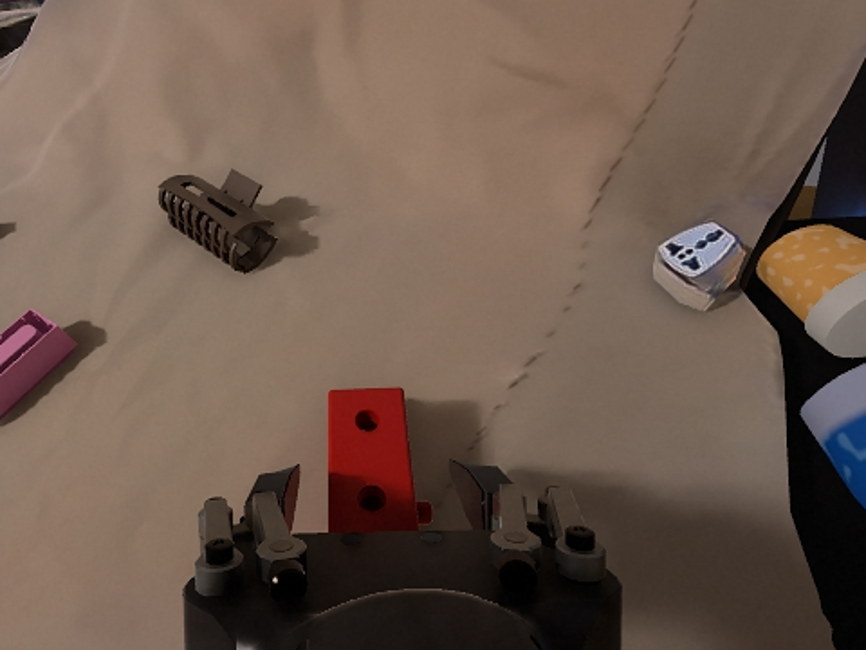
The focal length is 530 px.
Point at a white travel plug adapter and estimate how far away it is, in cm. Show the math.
Pixel: (702, 250)
Opposite edges: (673, 234), (726, 287)
Apparent span = sqrt((726 - 673)**2 + (287 - 234)**2) = 75 px
Actual span ~ 4.4 cm
Depth = focal length * actual span / apparent span = 530 * 4.4 / 75 = 31.1 cm
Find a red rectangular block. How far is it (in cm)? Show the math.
Pixel: (381, 455)
Opposite edges: (328, 459), (410, 459)
Apparent span = 410 - 328 = 82 px
Actual span ~ 3.4 cm
Depth = focal length * actual span / apparent span = 530 * 3.4 / 82 = 22.0 cm
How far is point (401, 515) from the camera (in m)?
0.206
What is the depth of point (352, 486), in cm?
21.4
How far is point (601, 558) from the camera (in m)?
0.110
